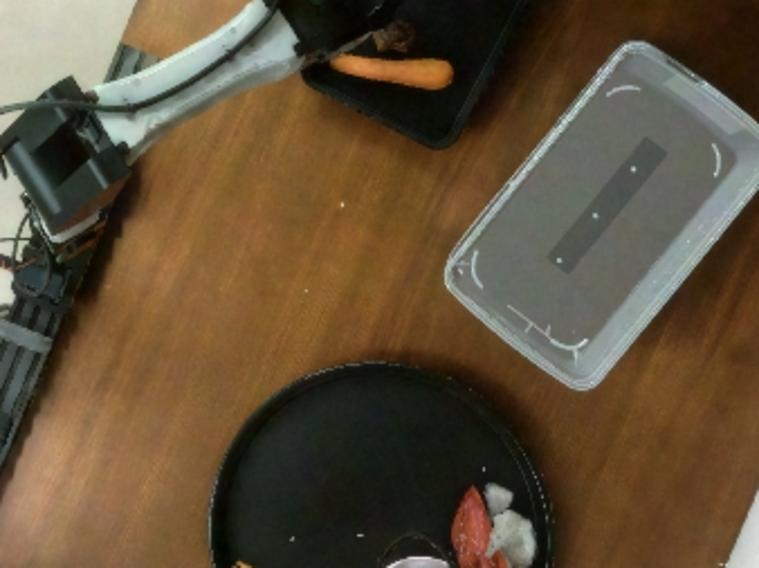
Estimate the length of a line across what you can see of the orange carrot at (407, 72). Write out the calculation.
Physical span ≈ 12.8 cm
Opposite edges: (332, 69), (453, 75)
Span in the image = √((453 - 332)² + (75 - 69)²) = 121 px
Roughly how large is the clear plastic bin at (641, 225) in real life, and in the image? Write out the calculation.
Physical span ≈ 32.2 cm
Opposite edges: (507, 343), (713, 88)
Span in the image = √((713 - 507)² + (343 - 88)²) = 328 px
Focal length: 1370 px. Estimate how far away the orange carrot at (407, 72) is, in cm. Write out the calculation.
Distance = focal length · physical span / span in the image = 1370 · 12.8 / 121 = 144.9 cm
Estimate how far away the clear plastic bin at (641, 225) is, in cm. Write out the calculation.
Distance = focal length · physical span / span in the image = 1370 · 32.2 / 328 = 134.5 cm
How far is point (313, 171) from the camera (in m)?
1.495
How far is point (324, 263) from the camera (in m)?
1.489
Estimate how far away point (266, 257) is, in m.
1.499
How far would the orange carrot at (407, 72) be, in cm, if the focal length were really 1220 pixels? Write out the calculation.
Distance = focal length · physical span / span in the image = 1220 · 12.8 / 121 = 129.1 cm
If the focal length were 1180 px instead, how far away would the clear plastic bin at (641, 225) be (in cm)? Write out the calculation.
Distance = focal length · physical span / span in the image = 1180 · 32.2 / 328 = 115.8 cm
